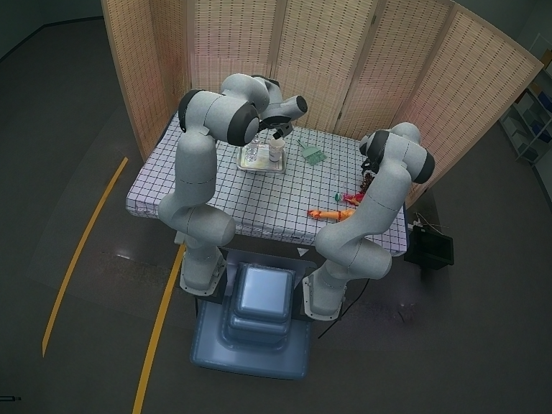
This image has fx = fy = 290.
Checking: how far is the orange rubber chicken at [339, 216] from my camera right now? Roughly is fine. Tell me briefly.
Around 1.3 metres.
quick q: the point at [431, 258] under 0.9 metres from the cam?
No.
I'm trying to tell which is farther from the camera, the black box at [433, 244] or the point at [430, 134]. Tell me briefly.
The black box at [433, 244] is deeper.
